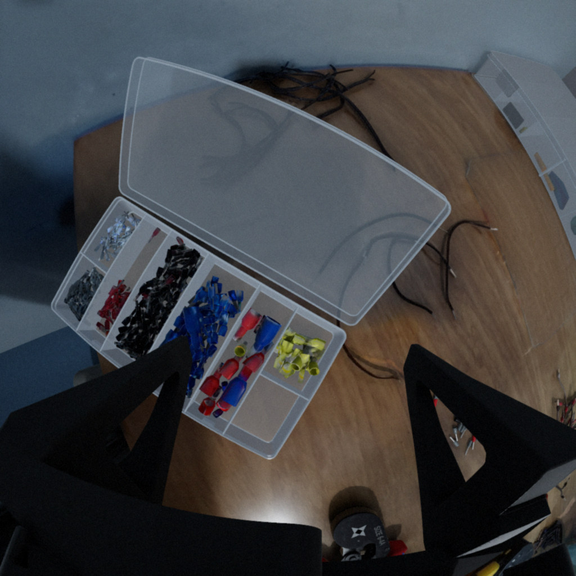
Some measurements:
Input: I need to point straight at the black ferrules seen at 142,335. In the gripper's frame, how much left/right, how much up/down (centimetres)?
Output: In the end effector's frame, pointing the fingers straight at the black ferrules seen at 142,335 calls for a shift of 11.0 cm to the left and 4.5 cm down.
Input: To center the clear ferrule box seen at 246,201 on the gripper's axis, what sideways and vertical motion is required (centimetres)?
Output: You'd move 3.3 cm to the left and 3.8 cm up.
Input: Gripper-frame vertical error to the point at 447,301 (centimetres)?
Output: The up/down move of the end effector in its own frame that lines it up with the point at 447,301 is 4.4 cm down.
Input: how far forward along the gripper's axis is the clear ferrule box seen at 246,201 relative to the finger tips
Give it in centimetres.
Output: 9.0 cm ahead.
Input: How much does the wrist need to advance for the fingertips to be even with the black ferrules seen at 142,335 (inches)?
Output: Something like 2.3 in.
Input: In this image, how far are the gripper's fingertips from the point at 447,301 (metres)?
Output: Around 0.173 m to the point at 447,301.
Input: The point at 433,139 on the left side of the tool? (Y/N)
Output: N
